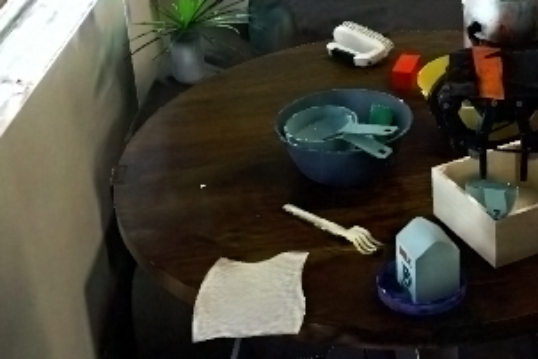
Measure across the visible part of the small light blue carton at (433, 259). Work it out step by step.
Actual size ~ 6.9 cm
Edge pixels: (396, 259), (459, 259)
Size in the image = 459 - 396 = 63 px
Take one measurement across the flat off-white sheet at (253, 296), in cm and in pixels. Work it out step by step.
Actual size ~ 11.6 cm
Edge pixels: (195, 301), (303, 292)
Size in the image = sqrt((303 - 195)**2 + (301 - 292)**2) = 108 px
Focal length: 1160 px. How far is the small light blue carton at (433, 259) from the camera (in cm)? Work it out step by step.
Distance = focal length * actual size / size in the image = 1160 * 6.9 / 63 = 127.0 cm
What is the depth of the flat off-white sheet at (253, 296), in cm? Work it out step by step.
Distance = focal length * actual size / size in the image = 1160 * 11.6 / 108 = 124.6 cm
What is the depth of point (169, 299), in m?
2.538
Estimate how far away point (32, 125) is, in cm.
224.2
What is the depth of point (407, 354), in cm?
177.3
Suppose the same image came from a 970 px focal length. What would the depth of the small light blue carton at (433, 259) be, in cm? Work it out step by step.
Distance = focal length * actual size / size in the image = 970 * 6.9 / 63 = 106.2 cm
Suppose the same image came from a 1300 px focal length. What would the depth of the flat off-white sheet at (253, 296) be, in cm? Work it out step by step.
Distance = focal length * actual size / size in the image = 1300 * 11.6 / 108 = 139.6 cm
